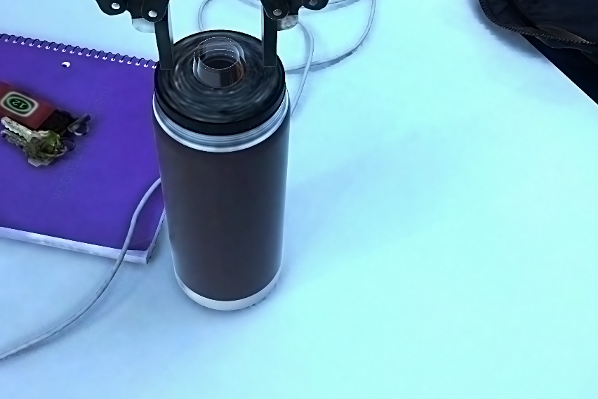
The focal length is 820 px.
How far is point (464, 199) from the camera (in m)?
0.707
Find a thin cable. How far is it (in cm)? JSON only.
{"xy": [302, 81], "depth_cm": 76.0}
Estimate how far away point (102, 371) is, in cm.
59.8
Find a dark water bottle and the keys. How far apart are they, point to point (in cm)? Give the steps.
Dark water bottle: pixel (222, 218), depth ≈ 52.4 cm
Keys: pixel (47, 123), depth ≈ 70.4 cm
Offset across the image ≈ 18.3 cm
Depth offset = 70.4 − 52.4 = 18.0 cm
Distance = √(offset across the image² + depth offset²) = √(18.3² + 18.0²) = 25.7 cm
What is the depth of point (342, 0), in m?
0.835
